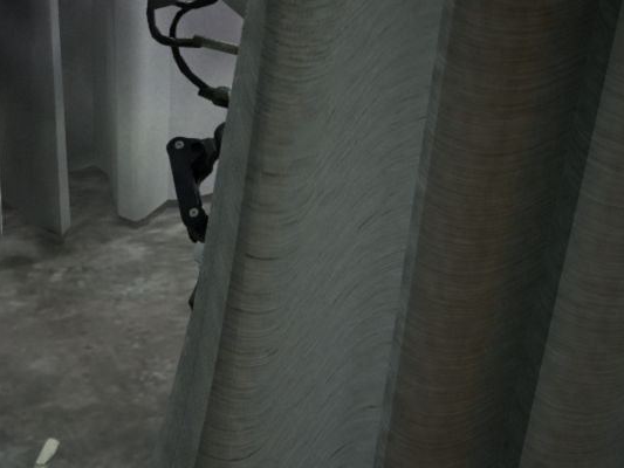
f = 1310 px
**What's the range from the camera to the point at (186, 319)?**
approx. 2.683 m

**How far is the point at (122, 21) to the point at (502, 308)?**
approx. 2.224 m

**Say how far the point at (505, 114) is from the point at (186, 319).**
approx. 2.303 m

**Can you tell how far the point at (122, 21) is from the camera?**
approx. 2.602 m

